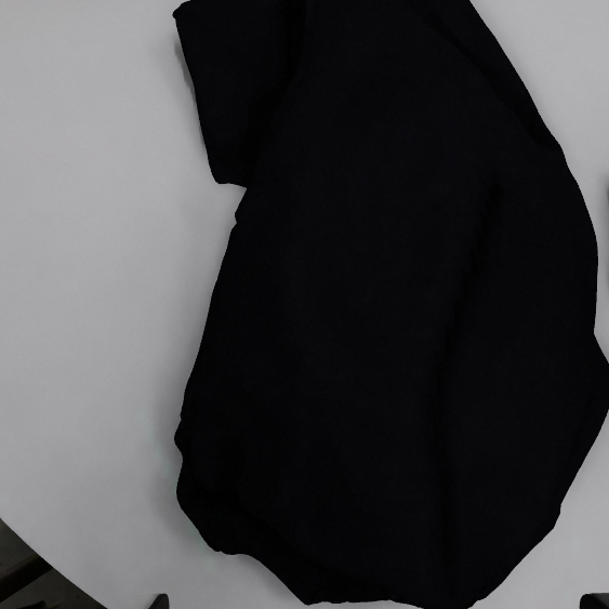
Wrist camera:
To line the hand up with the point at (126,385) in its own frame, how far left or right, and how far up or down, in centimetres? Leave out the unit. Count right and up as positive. [-13.3, 3.9]
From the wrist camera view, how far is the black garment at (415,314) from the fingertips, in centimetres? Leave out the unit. 15.4
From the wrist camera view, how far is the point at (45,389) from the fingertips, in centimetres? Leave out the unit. 26.7
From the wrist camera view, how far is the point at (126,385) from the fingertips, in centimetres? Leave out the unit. 23.6
